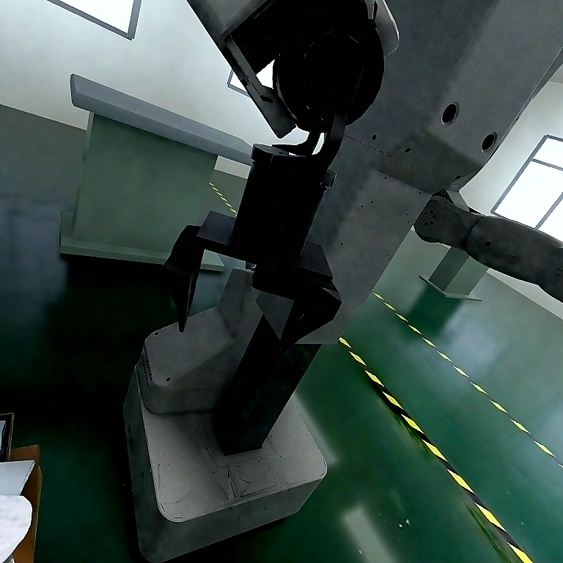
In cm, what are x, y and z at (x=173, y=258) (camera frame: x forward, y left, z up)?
(25.5, 8.1, 1.7)

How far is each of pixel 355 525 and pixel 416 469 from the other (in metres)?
0.47

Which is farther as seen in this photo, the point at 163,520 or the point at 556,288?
the point at 163,520

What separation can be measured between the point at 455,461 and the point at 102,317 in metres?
1.79

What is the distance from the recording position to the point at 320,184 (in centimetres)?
21.9

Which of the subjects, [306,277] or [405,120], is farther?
[405,120]

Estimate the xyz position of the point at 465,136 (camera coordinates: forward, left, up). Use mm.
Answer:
(521, -283, 223)

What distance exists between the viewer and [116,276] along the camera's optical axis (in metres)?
1.81

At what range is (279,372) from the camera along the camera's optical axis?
2.625 feet

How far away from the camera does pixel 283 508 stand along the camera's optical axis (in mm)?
977

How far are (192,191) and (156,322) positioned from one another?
2.714ft

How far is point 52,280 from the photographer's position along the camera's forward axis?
1.59m

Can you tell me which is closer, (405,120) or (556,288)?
(405,120)

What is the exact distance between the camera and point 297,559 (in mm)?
1001

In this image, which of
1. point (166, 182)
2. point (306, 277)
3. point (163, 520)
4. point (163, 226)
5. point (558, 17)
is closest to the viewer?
point (306, 277)

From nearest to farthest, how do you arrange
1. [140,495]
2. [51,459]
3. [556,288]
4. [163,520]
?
[556,288], [163,520], [140,495], [51,459]

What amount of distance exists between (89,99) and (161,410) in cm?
138.5

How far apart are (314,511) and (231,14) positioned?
1.34m

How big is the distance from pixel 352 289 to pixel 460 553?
47.78 inches

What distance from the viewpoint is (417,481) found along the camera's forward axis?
1439mm

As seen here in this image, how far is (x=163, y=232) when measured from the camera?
2.07 metres

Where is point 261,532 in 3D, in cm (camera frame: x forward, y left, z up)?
(102.4, 6.1, -75.9)

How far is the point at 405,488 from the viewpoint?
54.44 inches
